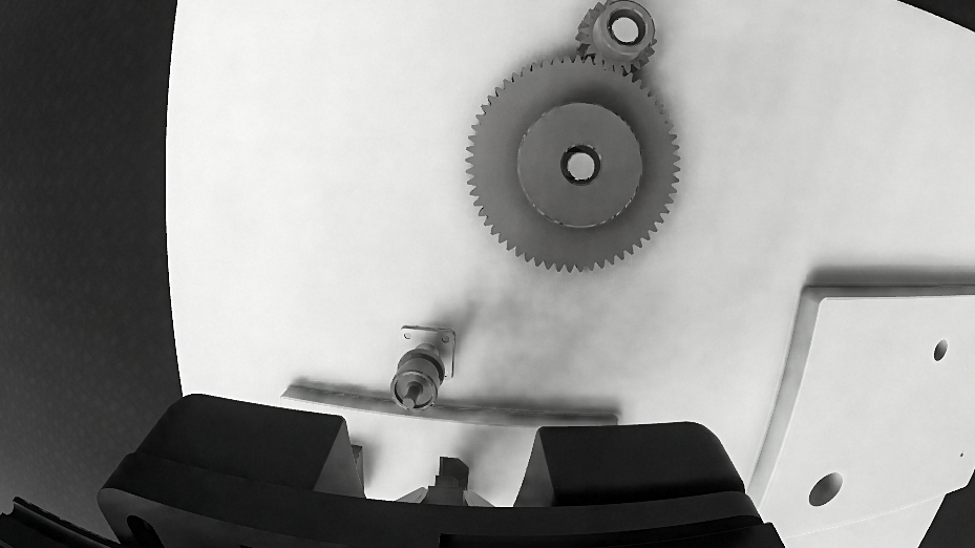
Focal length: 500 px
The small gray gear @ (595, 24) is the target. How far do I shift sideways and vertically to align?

4.2 centimeters right and 13.9 centimeters up

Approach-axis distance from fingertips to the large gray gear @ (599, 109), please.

2.3 centimeters

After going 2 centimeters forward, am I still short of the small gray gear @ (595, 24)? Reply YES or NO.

YES

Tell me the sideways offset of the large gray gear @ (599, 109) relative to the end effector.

4.1 centimeters right

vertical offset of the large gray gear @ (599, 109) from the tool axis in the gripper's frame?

11.6 centimeters up

